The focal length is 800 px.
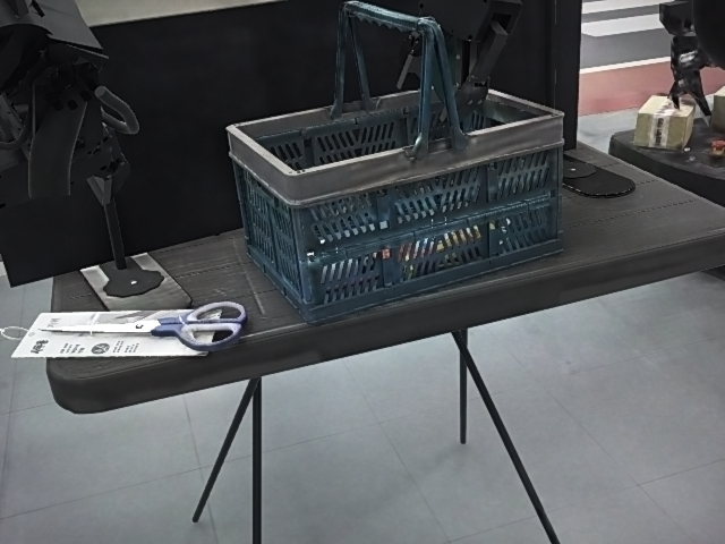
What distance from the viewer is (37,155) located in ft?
1.43

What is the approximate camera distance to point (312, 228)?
72.9cm

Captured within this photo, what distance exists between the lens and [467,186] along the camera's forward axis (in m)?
0.78

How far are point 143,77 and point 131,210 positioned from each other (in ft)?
0.49

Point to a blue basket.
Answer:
(361, 234)

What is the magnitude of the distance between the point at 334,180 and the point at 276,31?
0.30 metres

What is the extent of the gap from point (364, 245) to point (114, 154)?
26.4 centimetres

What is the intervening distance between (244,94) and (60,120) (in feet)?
1.72

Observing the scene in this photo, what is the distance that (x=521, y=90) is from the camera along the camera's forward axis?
1092 millimetres

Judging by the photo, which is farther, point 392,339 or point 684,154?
point 684,154

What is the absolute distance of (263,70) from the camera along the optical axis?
933mm

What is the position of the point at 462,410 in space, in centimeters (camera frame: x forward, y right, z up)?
(159.4, 19.9, -27.5)

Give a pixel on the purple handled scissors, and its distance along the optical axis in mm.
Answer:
(75, 332), 774 mm

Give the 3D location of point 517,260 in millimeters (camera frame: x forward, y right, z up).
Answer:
(840, 162, 12)

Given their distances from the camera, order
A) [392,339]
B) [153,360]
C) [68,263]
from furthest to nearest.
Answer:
1. [68,263]
2. [392,339]
3. [153,360]

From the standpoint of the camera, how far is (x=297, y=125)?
2.899ft

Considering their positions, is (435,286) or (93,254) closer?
(435,286)

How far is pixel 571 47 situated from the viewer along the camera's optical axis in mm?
1095

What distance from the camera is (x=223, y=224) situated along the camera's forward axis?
97.7 centimetres
